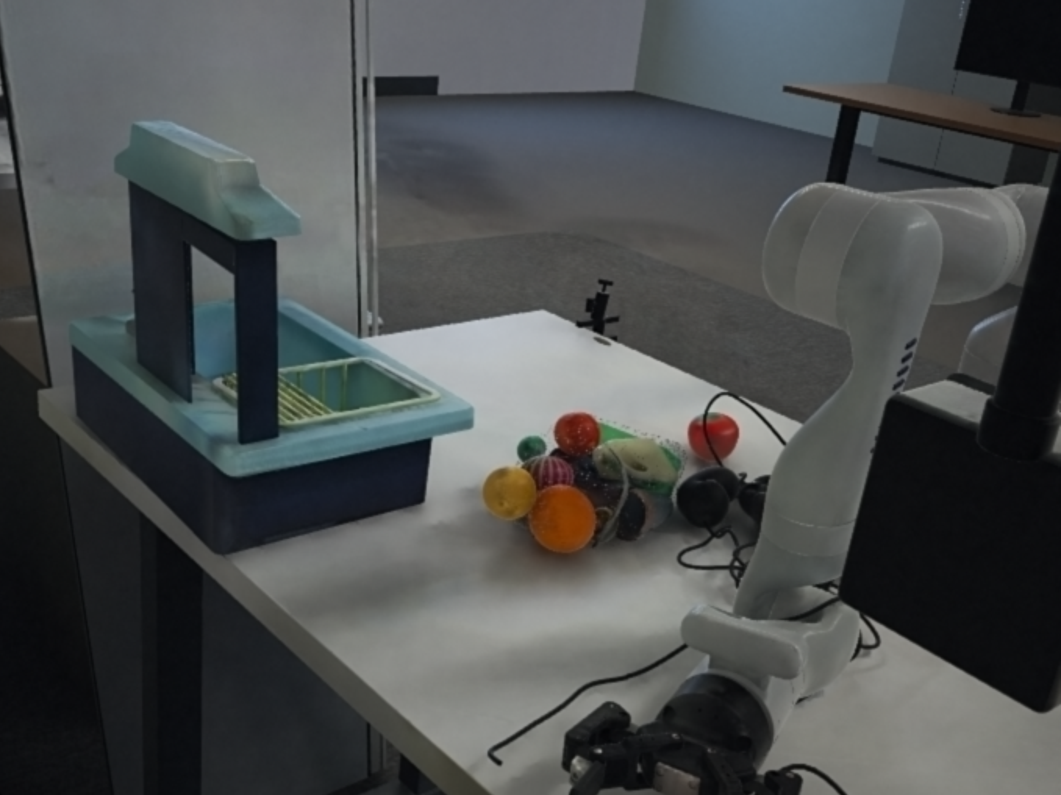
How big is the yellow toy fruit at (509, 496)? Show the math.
Physical span ~ 5.0 cm
Edge pixels: (509, 465), (509, 520)
Span in pixels = 520 - 465 = 55 px
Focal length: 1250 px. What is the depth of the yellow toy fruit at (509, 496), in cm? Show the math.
Distance = focal length * physical span / span in pixels = 1250 * 5.0 / 55 = 113.6 cm
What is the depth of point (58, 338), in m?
1.47
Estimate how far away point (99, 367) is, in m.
1.26
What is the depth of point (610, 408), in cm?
151.3
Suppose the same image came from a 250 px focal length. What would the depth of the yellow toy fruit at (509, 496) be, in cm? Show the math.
Distance = focal length * physical span / span in pixels = 250 * 5.0 / 55 = 22.7 cm
